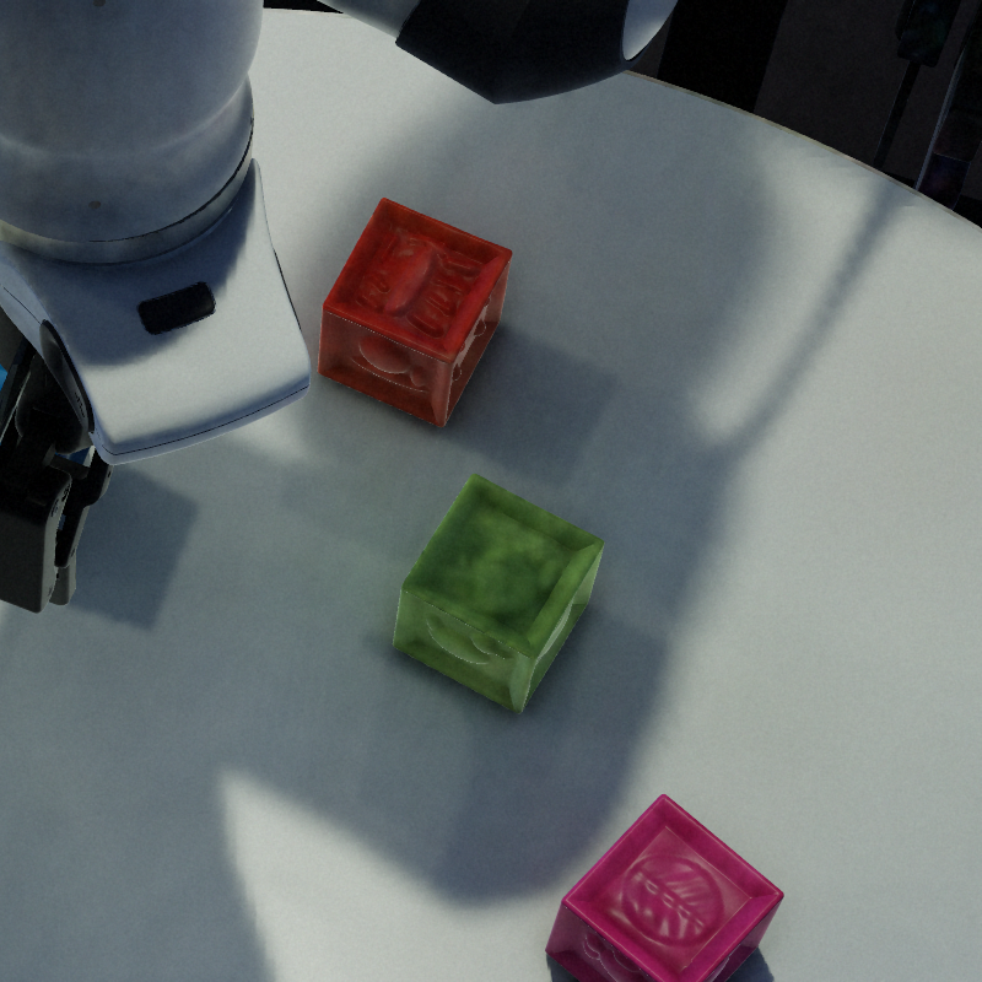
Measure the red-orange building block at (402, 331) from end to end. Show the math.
Physical span ≈ 7.3 cm
Edges: (374, 397), (450, 224)
Span in pixels = √((450 - 374)² + (397 - 224)²) = 189 px
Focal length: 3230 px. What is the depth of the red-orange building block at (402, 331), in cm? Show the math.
Distance from the camera = focal length · physical span / span in pixels = 3230 · 7.3 / 189 = 124.8 cm
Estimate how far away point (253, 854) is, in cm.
114.2
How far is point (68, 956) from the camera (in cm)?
112.4
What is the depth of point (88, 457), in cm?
121.2
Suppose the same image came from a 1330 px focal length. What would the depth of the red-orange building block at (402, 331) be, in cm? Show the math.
Distance from the camera = focal length · physical span / span in pixels = 1330 · 7.3 / 189 = 51.4 cm
